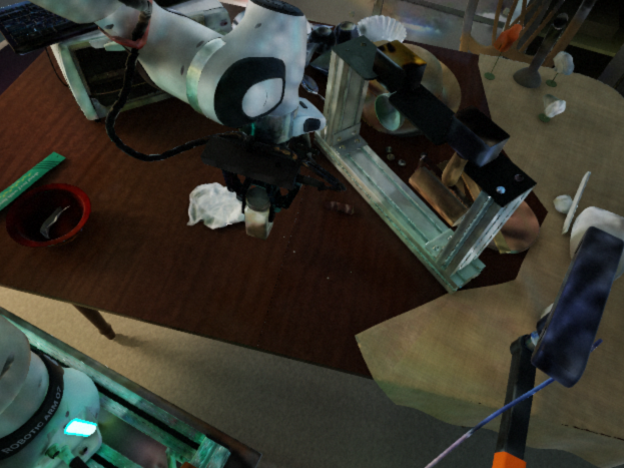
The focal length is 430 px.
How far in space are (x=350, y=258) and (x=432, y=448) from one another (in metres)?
0.886

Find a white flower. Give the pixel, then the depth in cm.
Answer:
(552,110), 107.4 cm

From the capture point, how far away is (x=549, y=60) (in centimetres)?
162.2

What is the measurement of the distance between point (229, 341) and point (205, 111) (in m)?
0.411

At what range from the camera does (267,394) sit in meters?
1.436

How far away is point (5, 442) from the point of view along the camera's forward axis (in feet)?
1.638

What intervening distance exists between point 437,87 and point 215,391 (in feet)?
3.747

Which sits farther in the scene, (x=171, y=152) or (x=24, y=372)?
(x=171, y=152)

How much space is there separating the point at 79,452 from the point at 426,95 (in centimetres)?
76.6

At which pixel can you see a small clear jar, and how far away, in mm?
[259, 220], 758 mm

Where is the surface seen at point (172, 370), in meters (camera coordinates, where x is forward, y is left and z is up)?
(1.457, 0.470, -0.460)

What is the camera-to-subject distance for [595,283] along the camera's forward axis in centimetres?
36.4

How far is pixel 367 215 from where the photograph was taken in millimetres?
917

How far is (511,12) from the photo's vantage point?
1555mm

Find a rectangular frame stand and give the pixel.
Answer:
(437, 253)

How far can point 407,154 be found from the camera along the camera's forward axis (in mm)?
1025

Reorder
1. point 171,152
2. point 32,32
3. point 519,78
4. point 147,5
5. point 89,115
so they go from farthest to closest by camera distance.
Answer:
1. point 519,78
2. point 89,115
3. point 32,32
4. point 171,152
5. point 147,5

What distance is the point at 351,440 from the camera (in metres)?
1.378

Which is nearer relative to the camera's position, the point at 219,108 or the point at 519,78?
the point at 219,108

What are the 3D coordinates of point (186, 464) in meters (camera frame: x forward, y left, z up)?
(0.608, 0.176, -0.324)
